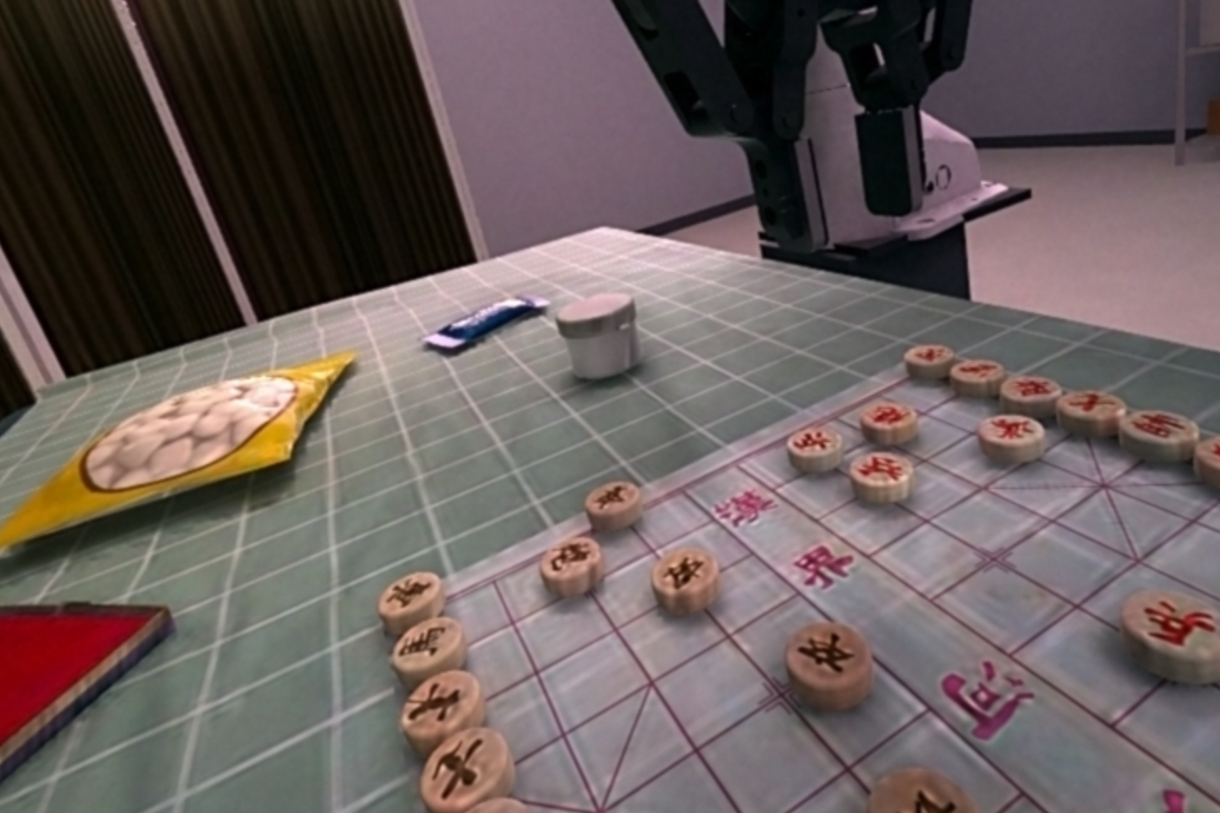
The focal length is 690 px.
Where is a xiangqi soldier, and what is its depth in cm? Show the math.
Pixel: (1169, 630)
Endpoints: (1177, 593), (1177, 680)
Span in the image = 680 − 593 = 87 px
Physical span ≈ 2.5 cm
Distance from the camera = focal length × physical span ÷ span in the image = 690 × 2.5 ÷ 87 = 19.8 cm
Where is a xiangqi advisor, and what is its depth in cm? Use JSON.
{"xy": [456, 775], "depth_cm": 19.2}
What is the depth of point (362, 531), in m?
0.352
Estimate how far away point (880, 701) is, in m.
0.198
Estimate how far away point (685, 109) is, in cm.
22.1
